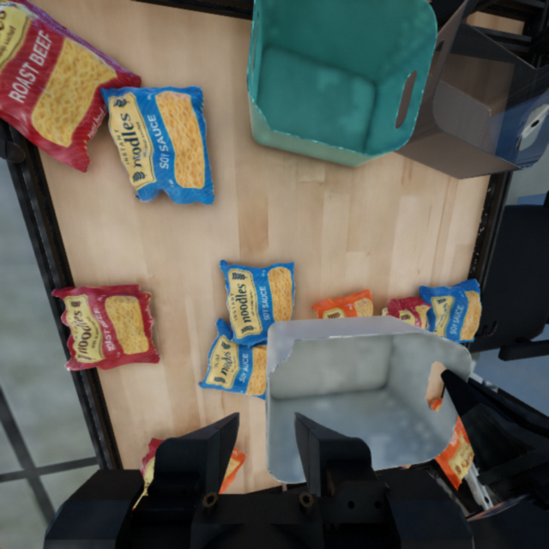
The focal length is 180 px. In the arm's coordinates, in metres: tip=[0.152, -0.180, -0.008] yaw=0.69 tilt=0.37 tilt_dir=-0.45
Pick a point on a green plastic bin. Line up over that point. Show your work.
Green plastic bin: at (305, 71)
Going straight down, the gripper lands at: (267, 411)
Gap right in the image ≈ 0.076 m
Gap up in the image ≈ 0.389 m
Image right, in the arm's axes = (cos(yaw), sin(yaw)) = (cos(0.69), sin(0.69)) = (0.771, 0.637)
Image up, in the arm's axes = (-sin(yaw), cos(yaw)) = (-0.637, 0.771)
Move = gap right × image right + gap up × image up = 0.076 × (0.771, 0.637) + 0.389 × (-0.637, 0.771) = (-0.189, 0.348) m
Target = tip + move = (0.152, -0.180) + (-0.189, 0.348) = (-0.037, 0.168) m
Distance to move = √((-0.189)² + 0.348²) = 0.396 m
Lined up already (within 0.02 m)? 0.396 ≥ 0.02, so no
